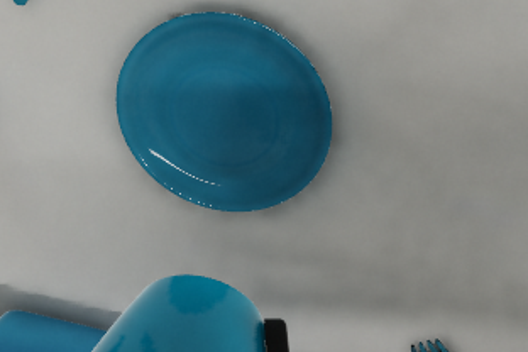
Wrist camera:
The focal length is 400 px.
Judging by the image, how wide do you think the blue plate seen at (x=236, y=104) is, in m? roughly 0.098 metres
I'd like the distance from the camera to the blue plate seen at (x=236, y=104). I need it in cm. 17.9 centimetres or so.
